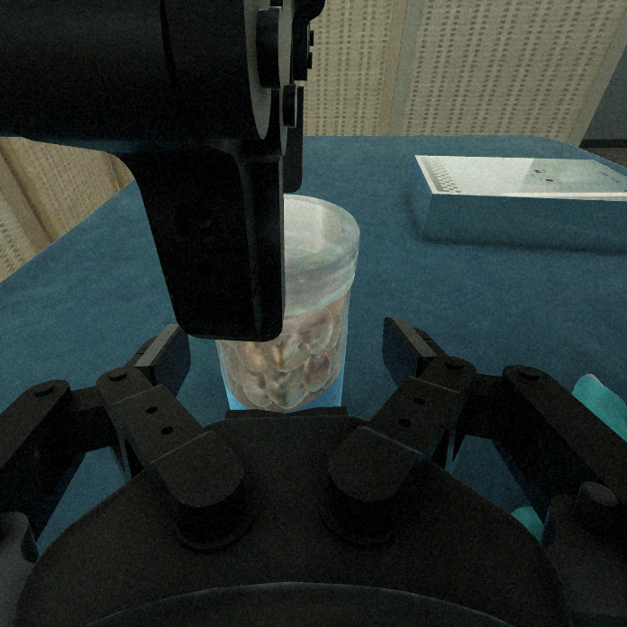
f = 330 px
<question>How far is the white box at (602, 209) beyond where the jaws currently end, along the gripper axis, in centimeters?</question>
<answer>14 centimeters</answer>
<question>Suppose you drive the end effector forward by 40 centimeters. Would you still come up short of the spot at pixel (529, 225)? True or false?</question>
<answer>false</answer>
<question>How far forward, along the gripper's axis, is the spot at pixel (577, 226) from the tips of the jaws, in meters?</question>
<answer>0.15 meters</answer>
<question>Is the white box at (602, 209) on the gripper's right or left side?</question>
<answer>right</answer>
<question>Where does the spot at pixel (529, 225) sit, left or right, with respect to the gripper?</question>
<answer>right</answer>
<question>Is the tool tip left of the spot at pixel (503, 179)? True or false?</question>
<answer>true</answer>
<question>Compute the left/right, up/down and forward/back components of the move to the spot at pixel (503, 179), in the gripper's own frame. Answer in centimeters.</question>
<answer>21 centimeters to the right / 7 centimeters up / 19 centimeters forward</answer>
